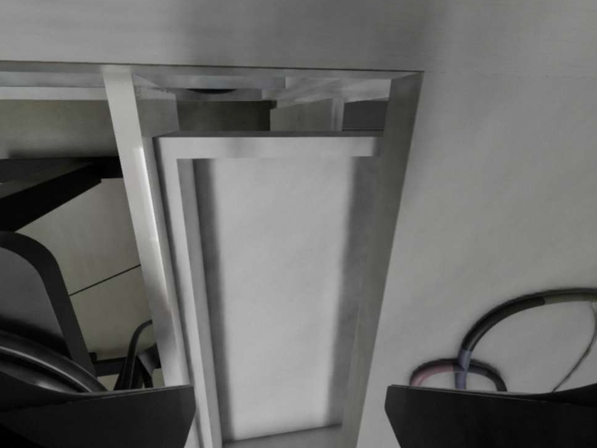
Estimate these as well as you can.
what is distance of the point at (562, 221) to the camera
Report lengths in centimetres. Number only.

25.3

From the camera's point of view, which is nearer: the point at (256, 380) or the point at (248, 164)?

point at (248, 164)

What's the range from the camera to the point at (169, 237) (centimetres)? Number only.

25.3

i need the depth for the point at (437, 366)
Report lengths in centimetres. Number only.

27.1

Work out which of the point at (160, 206) and the point at (110, 103) is closer to the camera.

point at (110, 103)

